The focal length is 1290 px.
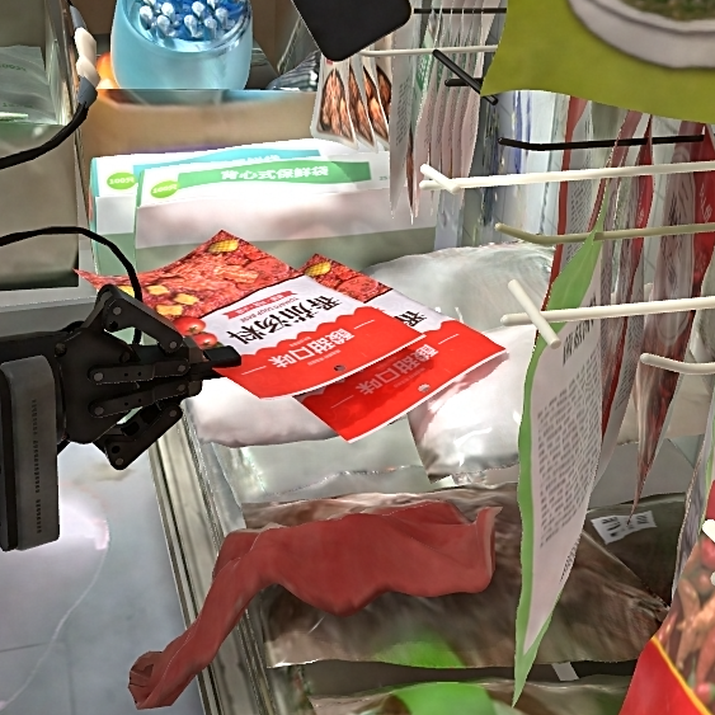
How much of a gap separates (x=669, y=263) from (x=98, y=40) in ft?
2.979

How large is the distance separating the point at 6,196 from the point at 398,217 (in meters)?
0.365

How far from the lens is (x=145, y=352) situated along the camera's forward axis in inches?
33.91

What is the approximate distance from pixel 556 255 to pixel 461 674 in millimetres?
272

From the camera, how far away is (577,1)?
490mm

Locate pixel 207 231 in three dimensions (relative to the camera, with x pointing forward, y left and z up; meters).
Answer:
(1.081, 0.125, 0.106)

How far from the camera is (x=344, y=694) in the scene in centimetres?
80.2

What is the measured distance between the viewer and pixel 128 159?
1.143 m

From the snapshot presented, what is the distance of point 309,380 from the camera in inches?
34.63

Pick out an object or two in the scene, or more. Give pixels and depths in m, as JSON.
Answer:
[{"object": "red tomato soup base packet", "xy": [253, 307], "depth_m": 0.960}, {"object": "hook rack", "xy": [711, 528], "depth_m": 0.346}, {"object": "red cloth", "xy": [410, 546], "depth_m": 0.772}]

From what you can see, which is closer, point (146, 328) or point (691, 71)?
point (691, 71)

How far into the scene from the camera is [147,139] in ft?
3.883

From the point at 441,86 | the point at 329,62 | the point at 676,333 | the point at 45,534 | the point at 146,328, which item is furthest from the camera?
the point at 329,62

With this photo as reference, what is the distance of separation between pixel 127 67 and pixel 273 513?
0.497m

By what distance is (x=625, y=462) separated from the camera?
3.281 feet

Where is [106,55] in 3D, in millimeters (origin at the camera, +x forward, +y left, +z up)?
(1260, 247, 297)

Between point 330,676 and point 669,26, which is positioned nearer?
point 669,26

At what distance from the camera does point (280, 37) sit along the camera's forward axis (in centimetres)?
151.7
